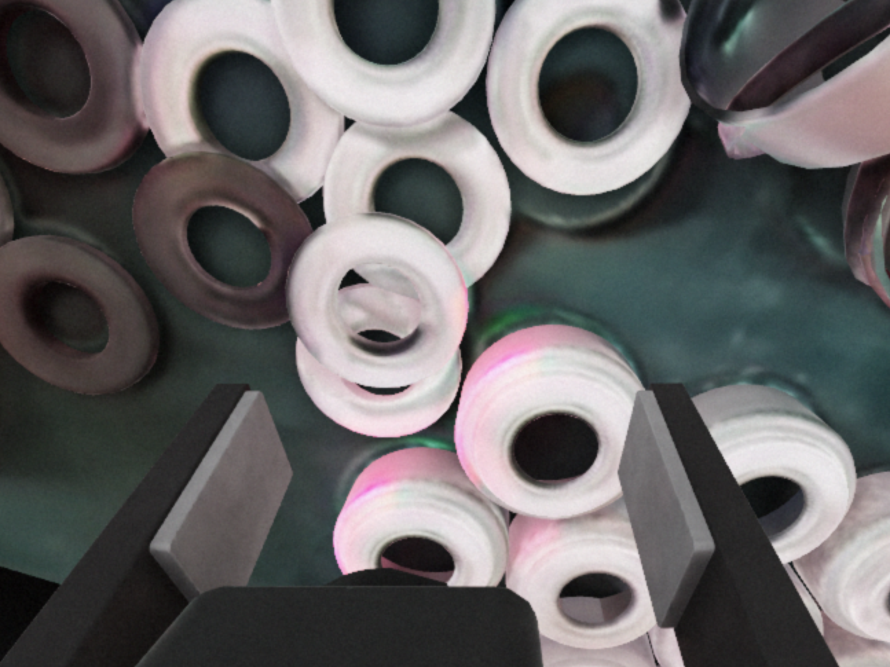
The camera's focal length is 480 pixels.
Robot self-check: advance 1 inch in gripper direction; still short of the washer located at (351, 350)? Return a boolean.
true
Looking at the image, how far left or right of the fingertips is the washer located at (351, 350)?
left: 1.5 inches
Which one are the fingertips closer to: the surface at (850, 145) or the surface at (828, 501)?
the surface at (850, 145)
